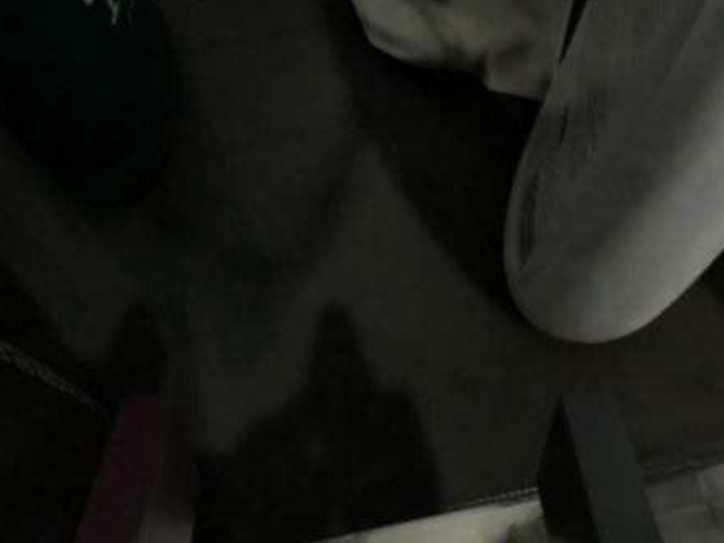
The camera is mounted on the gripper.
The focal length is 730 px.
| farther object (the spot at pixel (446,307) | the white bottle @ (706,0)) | The spot at pixel (446,307) |
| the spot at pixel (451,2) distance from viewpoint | 0.258 m |
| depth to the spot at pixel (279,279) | 0.239 m |
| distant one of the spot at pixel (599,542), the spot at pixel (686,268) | The spot at pixel (686,268) |
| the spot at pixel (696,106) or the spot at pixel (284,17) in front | The spot at pixel (696,106) |
